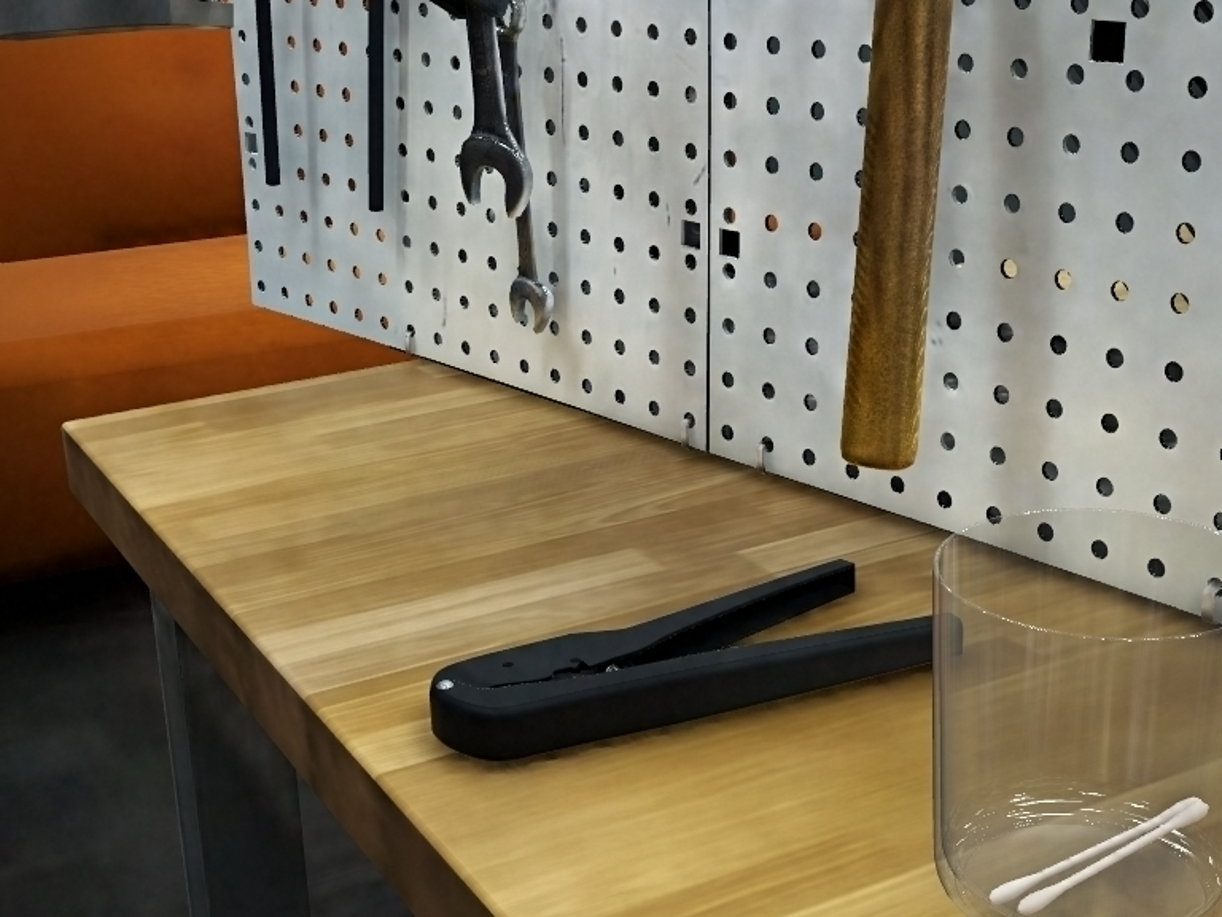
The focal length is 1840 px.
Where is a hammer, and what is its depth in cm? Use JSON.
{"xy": [910, 39], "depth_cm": 64.9}
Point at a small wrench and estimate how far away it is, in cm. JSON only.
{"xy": [529, 276], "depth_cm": 90.8}
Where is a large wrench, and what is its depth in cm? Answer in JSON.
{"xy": [497, 136], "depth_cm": 77.5}
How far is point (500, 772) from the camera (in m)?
0.59
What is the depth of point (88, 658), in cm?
241.3
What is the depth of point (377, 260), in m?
1.04
